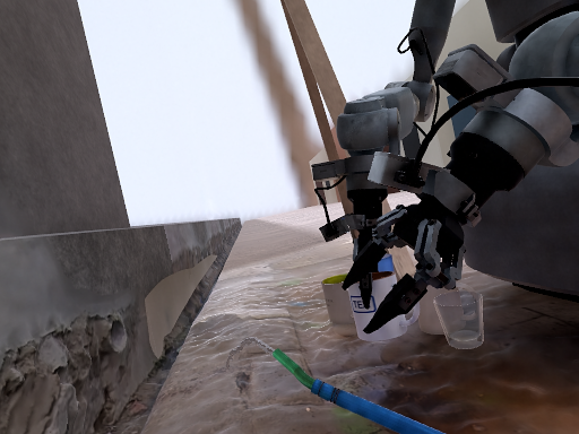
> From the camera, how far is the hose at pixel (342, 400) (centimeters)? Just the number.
45.3
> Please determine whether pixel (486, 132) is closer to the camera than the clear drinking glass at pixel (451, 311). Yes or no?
Yes.
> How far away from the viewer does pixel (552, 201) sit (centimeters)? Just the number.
54.8
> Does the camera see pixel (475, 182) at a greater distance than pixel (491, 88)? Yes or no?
Yes.
